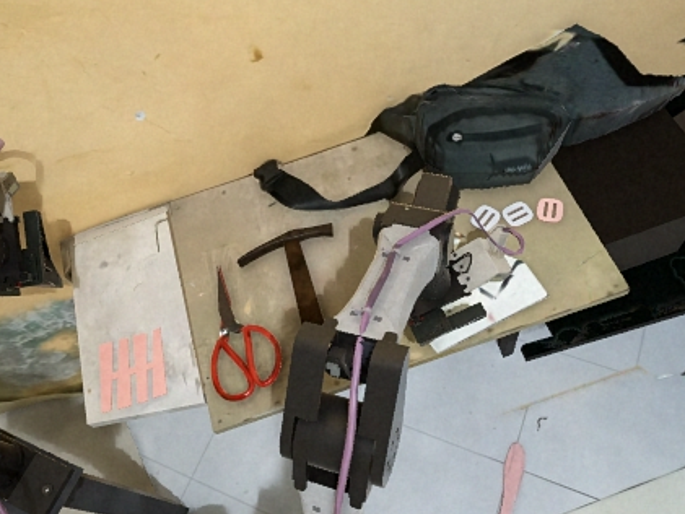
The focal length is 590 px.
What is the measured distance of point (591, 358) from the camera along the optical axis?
145.8 cm

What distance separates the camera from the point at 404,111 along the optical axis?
3.381 feet

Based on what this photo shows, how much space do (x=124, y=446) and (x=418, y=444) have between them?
2.451ft

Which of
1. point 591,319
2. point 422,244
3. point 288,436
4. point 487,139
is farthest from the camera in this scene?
point 591,319

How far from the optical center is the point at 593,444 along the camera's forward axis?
136.3 cm

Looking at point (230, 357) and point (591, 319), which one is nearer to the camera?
point (230, 357)

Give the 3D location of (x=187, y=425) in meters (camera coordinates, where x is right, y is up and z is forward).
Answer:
(-0.398, -0.437, 1.537)

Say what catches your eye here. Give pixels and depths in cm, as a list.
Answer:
- red handled scissors (223, 306): 94.5 cm
- dark bag (510, 142): 87.7 cm
- brown wooden handled hammer (285, 241): 97.4 cm

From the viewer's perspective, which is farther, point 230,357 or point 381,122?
point 381,122

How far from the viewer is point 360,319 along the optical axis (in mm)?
495

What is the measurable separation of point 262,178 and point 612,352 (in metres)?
0.986

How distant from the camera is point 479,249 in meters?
0.785

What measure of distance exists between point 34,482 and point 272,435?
705mm

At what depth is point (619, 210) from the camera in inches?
36.54

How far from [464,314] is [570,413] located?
2.570 ft

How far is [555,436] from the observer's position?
138.4 cm

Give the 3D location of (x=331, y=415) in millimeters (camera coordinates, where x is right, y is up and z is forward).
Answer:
(-9, -130, 484)

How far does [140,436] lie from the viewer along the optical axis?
1542 mm
